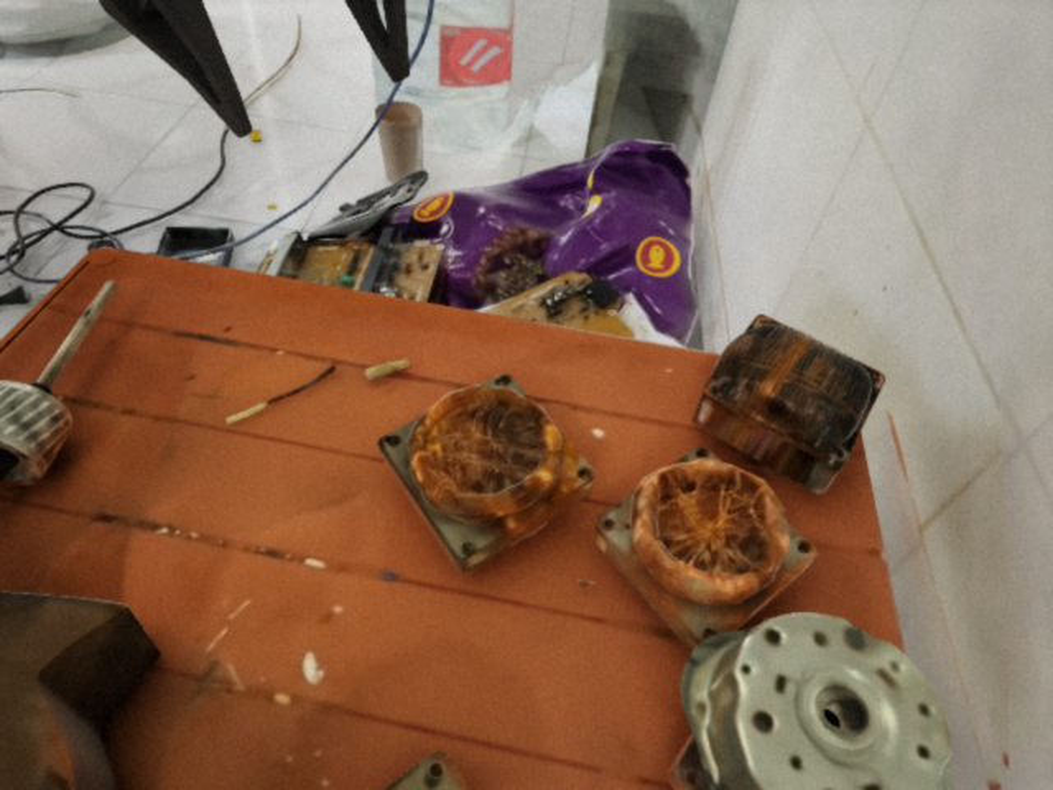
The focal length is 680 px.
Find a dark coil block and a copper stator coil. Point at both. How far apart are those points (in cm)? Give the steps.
Dark coil block: at (803, 413), depth ≈ 33.7 cm
Copper stator coil: at (481, 448), depth ≈ 31.7 cm
Offset across the image ≈ 15.9 cm
Depth offset = 33.7 - 31.7 = 2.0 cm
Total distance = √(offset across the image² + depth offset²) = √(15.9² + 2.0²) = 16.0 cm
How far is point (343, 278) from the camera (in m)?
0.930
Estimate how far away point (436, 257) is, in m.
0.915
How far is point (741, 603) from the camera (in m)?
0.288
